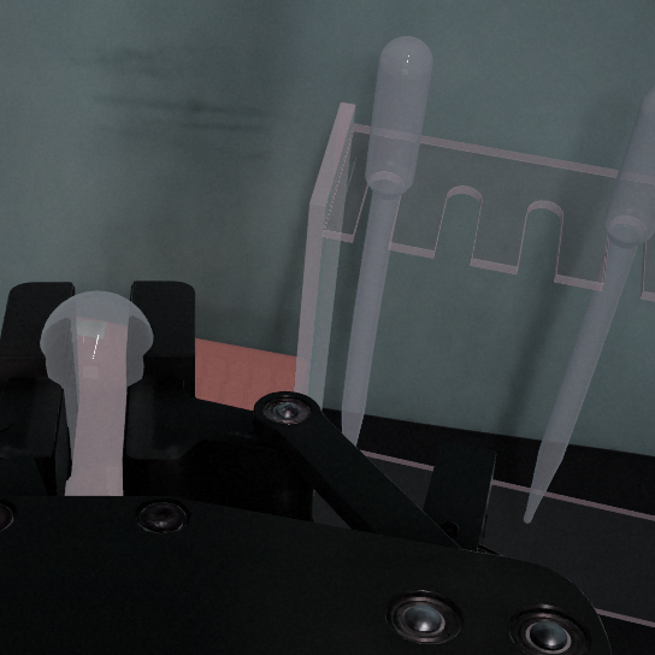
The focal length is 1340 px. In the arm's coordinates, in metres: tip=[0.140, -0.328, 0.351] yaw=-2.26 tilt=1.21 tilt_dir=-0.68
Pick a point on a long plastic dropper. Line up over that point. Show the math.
Long plastic dropper: pixel (388, 151)
Going straight down, the gripper lands: below the image
Offset right in the image ≈ 0.066 m
Offset up in the image ≈ 0.165 m
Image right, in the arm's axes = (cos(yaw), sin(yaw)) = (cos(-2.26), sin(-2.26)) = (-0.636, -0.772)
Image up, in the arm's axes = (-sin(yaw), cos(yaw)) = (0.772, -0.636)
Move = offset right × image right + offset up × image up = 0.066 × (-0.636, -0.772) + 0.165 × (0.772, -0.636) = (0.085, -0.156) m
Target = tip + move = (0.140, -0.328) + (0.085, -0.156) = (0.225, -0.484) m
Distance to move = √(0.085² + (-0.156)²) = 0.178 m
Lined up before moving (within 0.02 m)? 0.178 ≥ 0.02, so no
